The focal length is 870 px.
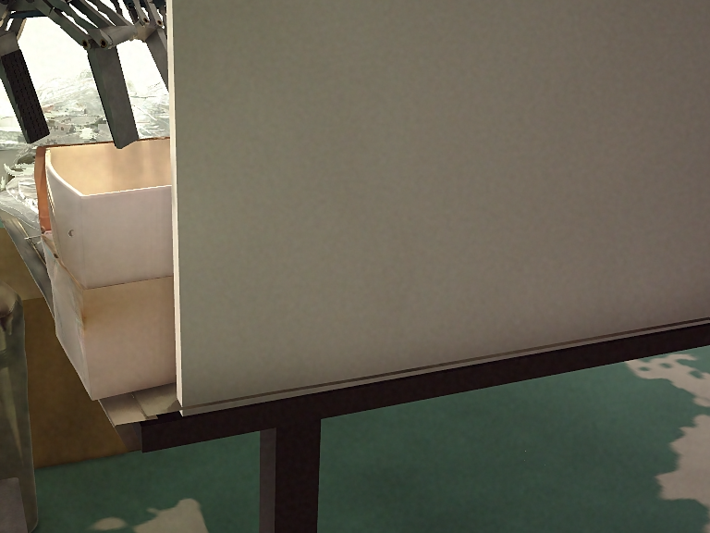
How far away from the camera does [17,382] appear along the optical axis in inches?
68.15

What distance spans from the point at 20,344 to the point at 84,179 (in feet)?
2.907

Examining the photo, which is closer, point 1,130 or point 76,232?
point 76,232

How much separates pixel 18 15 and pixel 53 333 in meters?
1.453

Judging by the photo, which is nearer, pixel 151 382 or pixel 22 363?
pixel 151 382

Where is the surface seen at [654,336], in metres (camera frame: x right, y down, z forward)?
(0.364, 0.085, 1.061)

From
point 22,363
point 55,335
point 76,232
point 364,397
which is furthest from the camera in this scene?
point 55,335

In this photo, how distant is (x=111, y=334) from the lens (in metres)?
0.814

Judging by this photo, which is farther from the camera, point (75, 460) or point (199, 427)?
point (75, 460)

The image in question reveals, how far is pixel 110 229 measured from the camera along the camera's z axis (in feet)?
2.568

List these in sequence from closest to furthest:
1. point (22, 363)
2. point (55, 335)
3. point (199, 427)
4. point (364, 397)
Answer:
point (199, 427)
point (364, 397)
point (22, 363)
point (55, 335)

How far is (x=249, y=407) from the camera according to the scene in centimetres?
85.1

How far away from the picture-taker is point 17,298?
1.740m

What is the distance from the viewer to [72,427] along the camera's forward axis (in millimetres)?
2090

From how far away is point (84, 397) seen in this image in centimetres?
207.8

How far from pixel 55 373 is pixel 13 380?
313 millimetres

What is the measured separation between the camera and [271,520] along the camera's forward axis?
37.25 inches

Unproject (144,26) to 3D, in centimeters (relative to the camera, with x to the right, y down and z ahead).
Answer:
(-21.7, -24.8, 90.4)

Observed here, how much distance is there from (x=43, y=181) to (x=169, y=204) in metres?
0.209

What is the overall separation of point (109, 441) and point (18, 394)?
1.432 ft

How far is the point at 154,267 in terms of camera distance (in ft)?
2.690

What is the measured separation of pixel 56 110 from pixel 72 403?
92.8cm

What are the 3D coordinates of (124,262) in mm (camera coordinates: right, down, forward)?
(-211, -4, 801)
